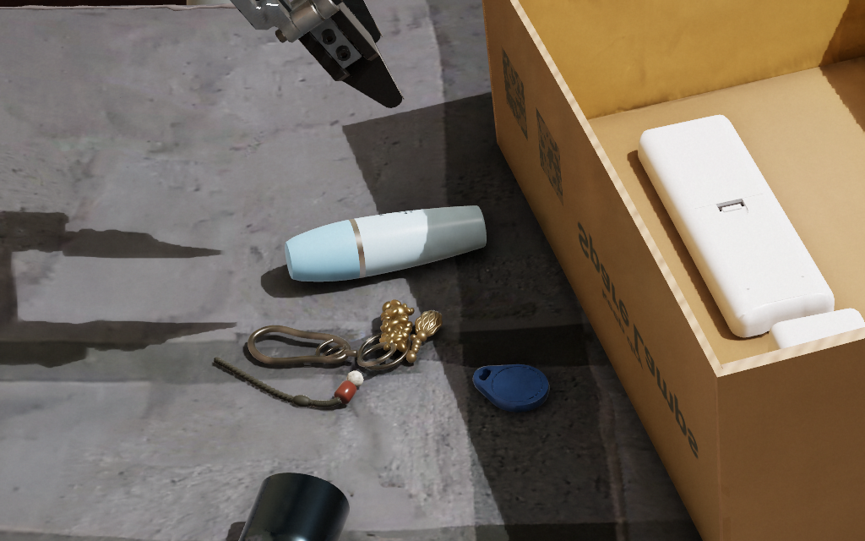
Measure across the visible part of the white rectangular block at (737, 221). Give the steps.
Actual size ≈ 4.7 cm
Opposite edges: (686, 249), (777, 200)
Size in the image = √((777 − 686)² + (249 − 200)²) = 103 px
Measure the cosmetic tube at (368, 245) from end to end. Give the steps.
Actual size ≈ 9.0 cm
Opposite edges: (286, 262), (484, 222)
Size in the image = √((484 − 286)² + (262 − 222)²) = 202 px
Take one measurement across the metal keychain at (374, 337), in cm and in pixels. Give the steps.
Actual size ≈ 8.0 cm
Opposite edges: (260, 361), (442, 323)
Size in the image = √((442 − 260)² + (361 − 323)²) = 186 px
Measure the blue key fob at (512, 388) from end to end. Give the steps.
Actual size ≈ 3.1 cm
Opposite edges: (476, 388), (549, 388)
Size in the image = 549 − 476 = 73 px
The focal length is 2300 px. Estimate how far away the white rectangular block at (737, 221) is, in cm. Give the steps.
Depth = focal length × actual size ÷ size in the image = 2300 × 4.7 ÷ 103 = 105.0 cm
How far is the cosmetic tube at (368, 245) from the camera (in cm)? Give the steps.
Depth = focal length × actual size ÷ size in the image = 2300 × 9.0 ÷ 202 = 102.5 cm
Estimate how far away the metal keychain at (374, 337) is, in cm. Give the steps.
Depth = focal length × actual size ÷ size in the image = 2300 × 8.0 ÷ 186 = 98.9 cm
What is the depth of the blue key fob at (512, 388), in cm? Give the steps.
Depth = focal length × actual size ÷ size in the image = 2300 × 3.1 ÷ 73 = 97.7 cm
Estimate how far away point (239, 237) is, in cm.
105.6
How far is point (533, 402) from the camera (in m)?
0.95
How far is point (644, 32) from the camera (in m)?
1.08
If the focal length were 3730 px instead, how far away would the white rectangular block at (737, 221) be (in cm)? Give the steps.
Depth = focal length × actual size ÷ size in the image = 3730 × 4.7 ÷ 103 = 170.2 cm
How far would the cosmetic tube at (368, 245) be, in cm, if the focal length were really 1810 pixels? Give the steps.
Depth = focal length × actual size ÷ size in the image = 1810 × 9.0 ÷ 202 = 80.6 cm
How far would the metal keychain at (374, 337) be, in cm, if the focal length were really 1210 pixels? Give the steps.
Depth = focal length × actual size ÷ size in the image = 1210 × 8.0 ÷ 186 = 52.0 cm
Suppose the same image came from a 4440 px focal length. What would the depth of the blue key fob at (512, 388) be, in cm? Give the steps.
Depth = focal length × actual size ÷ size in the image = 4440 × 3.1 ÷ 73 = 188.5 cm
